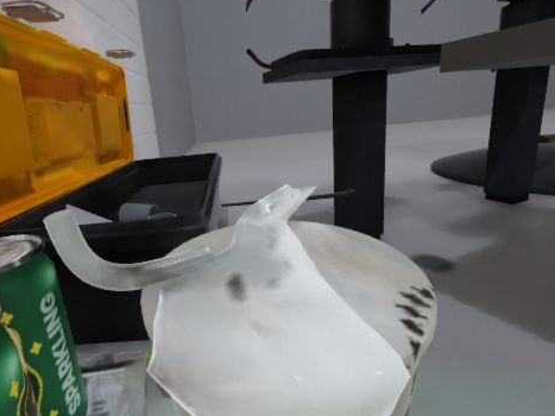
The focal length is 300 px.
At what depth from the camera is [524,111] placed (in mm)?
504

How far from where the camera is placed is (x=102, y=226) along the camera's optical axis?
0.202 m

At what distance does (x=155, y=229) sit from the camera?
0.208 metres

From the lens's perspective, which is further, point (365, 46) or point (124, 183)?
point (124, 183)

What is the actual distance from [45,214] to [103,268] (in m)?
0.243

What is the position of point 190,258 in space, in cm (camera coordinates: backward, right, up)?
(-9.0, -2.9, -1.5)

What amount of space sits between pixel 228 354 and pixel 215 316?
0.011 m

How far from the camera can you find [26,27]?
0.752ft

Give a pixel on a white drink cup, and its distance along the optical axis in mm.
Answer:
[339, 309], 69 mm

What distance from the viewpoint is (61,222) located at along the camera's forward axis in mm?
69

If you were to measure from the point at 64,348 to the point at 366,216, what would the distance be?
33.9 centimetres

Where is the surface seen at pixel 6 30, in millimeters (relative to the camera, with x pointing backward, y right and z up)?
(-221, -254, 164)

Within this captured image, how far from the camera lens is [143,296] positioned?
80 mm

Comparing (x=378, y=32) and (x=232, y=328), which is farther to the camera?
(x=378, y=32)

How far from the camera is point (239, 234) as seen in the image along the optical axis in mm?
111

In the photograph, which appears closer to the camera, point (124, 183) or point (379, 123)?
point (379, 123)

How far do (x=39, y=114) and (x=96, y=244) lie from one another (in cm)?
19.7

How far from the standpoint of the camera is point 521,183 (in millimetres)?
544
